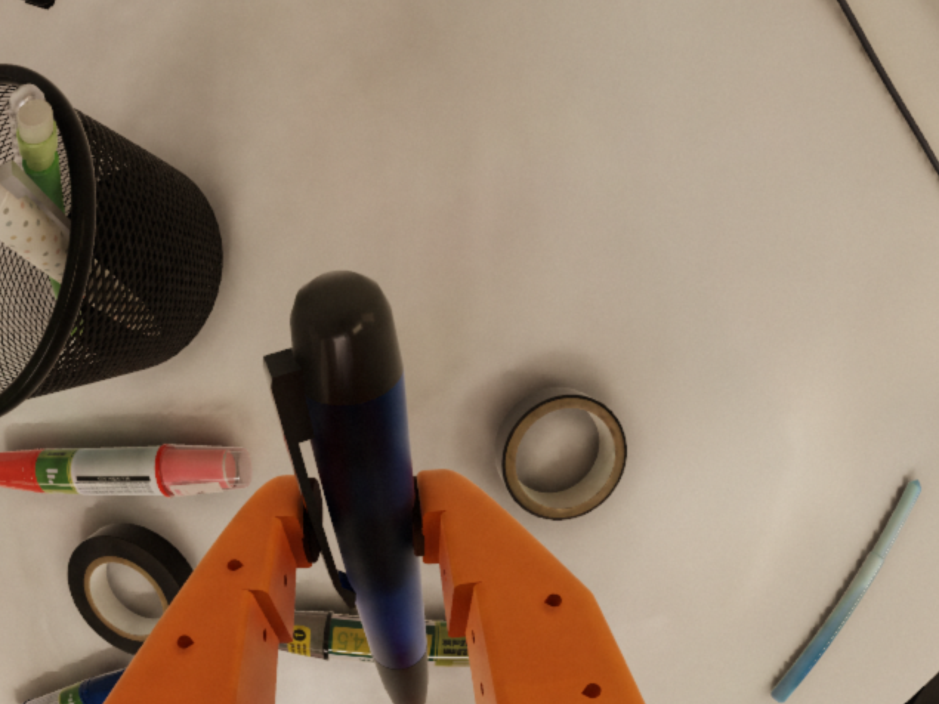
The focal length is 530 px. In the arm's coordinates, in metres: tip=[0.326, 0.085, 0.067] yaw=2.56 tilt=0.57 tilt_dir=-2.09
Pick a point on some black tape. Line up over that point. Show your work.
Black tape: at (164, 567)
Going straight down, the gripper lands at: (412, 367)
Error right in the image ≈ -0.103 m
Error up in the image ≈ -0.076 m
Image right, in the arm's axes = (cos(yaw), sin(yaw)) = (cos(2.56), sin(2.56)) = (-0.836, 0.549)
Image up, in the arm's axes = (-sin(yaw), cos(yaw)) = (-0.549, -0.836)
Move = error right * image right + error up * image up = -0.103 * (-0.836, 0.549) + (-0.076) * (-0.549, -0.836) = (0.128, 0.007) m
Target = tip + move = (0.326, 0.085) + (0.128, 0.007) = (0.454, 0.092) m
Distance to move = sqrt(0.128^2 + 0.007^2) = 0.128 m
Lined up to begin with (within 0.02 m)? 0.128 >= 0.02, so no
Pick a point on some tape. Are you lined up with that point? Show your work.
Tape: at (604, 466)
Going straight down, the gripper lands at: (412, 367)
Error right in the image ≈ 0.070 m
Error up in the image ≈ -0.041 m
Image right, in the arm's axes = (cos(yaw), sin(yaw)) = (cos(2.56), sin(2.56)) = (-0.836, 0.549)
Image up, in the arm's axes = (-sin(yaw), cos(yaw)) = (-0.549, -0.836)
Move = error right * image right + error up * image up = 0.070 * (-0.836, 0.549) + (-0.041) * (-0.549, -0.836) = (-0.036, 0.073) m
Target = tip + move = (0.326, 0.085) + (-0.036, 0.073) = (0.290, 0.158) m
Distance to move = sqrt((-0.036)^2 + 0.073^2) = 0.081 m
Lined up (within 0.02 m)? 0.081 >= 0.02, so no
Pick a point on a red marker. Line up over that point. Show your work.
Red marker: at (64, 463)
Going straight down, the gripper lands at: (412, 367)
Error right in the image ≈ -0.142 m
Error up in the image ≈ -0.033 m
Image right, in the arm's axes = (cos(yaw), sin(yaw)) = (cos(2.56), sin(2.56)) = (-0.836, 0.549)
Image up, in the arm's axes = (-sin(yaw), cos(yaw)) = (-0.549, -0.836)
Move = error right * image right + error up * image up = -0.142 * (-0.836, 0.549) + (-0.033) * (-0.549, -0.836) = (0.137, -0.050) m
Target = tip + move = (0.326, 0.085) + (0.137, -0.050) = (0.463, 0.035) m
Distance to move = sqrt(0.137^2 + (-0.050)^2) = 0.146 m
Lined up to begin with (within 0.02 m)? 0.146 >= 0.02, so no
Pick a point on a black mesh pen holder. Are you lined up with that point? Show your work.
Black mesh pen holder: at (145, 213)
Going straight down, the gripper lands at: (412, 367)
Error right in the image ≈ -0.069 m
Error up in the image ≈ 0.050 m
Image right, in the arm's axes = (cos(yaw), sin(yaw)) = (cos(2.56), sin(2.56)) = (-0.836, 0.549)
Image up, in the arm's axes = (-sin(yaw), cos(yaw)) = (-0.549, -0.836)
Move = error right * image right + error up * image up = -0.069 * (-0.836, 0.549) + 0.050 * (-0.549, -0.836) = (0.030, -0.080) m
Target = tip + move = (0.326, 0.085) + (0.030, -0.080) = (0.356, 0.005) m
Distance to move = sqrt(0.030^2 + (-0.080)^2) = 0.085 m
Lined up (within 0.02 m)? 0.085 >= 0.02, so no
